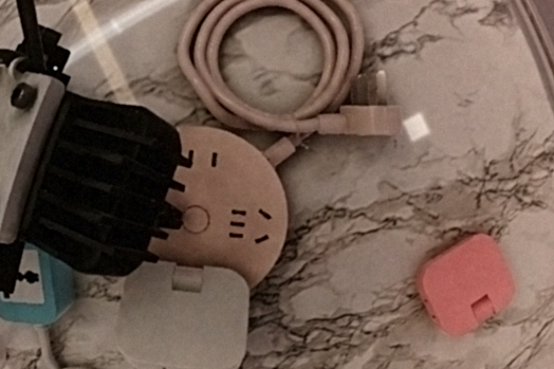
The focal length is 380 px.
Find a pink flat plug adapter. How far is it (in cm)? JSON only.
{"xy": [478, 275], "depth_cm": 23.0}
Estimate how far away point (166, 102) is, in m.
0.22
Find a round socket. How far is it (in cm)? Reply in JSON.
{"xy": [217, 195], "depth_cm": 20.5}
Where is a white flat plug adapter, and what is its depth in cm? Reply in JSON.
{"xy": [155, 326], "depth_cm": 17.8}
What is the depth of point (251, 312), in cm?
24.8
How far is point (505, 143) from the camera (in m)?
0.24
